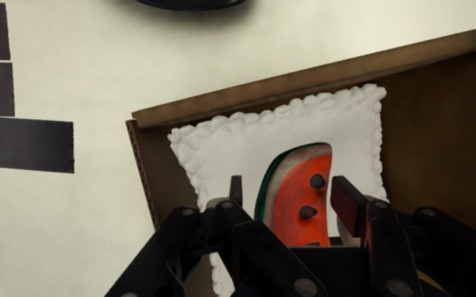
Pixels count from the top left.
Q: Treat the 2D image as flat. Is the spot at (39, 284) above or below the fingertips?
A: In the 2D image, the spot at (39, 284) is below the fingertips.
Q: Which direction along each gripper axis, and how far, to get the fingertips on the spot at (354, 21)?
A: In the gripper's own frame, the offset from the fingertips to the spot at (354, 21) is 0.064 m to the right, 0.115 m up and 0.072 m forward.
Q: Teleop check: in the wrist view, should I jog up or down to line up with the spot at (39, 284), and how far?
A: Approximately 0.139 m down.
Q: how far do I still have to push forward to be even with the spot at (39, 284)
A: 0.052 m more.
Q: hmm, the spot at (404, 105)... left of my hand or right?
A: Right, that's it.
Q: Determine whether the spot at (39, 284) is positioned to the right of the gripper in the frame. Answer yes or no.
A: No
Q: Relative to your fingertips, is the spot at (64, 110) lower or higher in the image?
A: In the image, the spot at (64, 110) appears higher than the fingertips.
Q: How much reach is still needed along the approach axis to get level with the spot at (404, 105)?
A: Approx. 0.011 m.
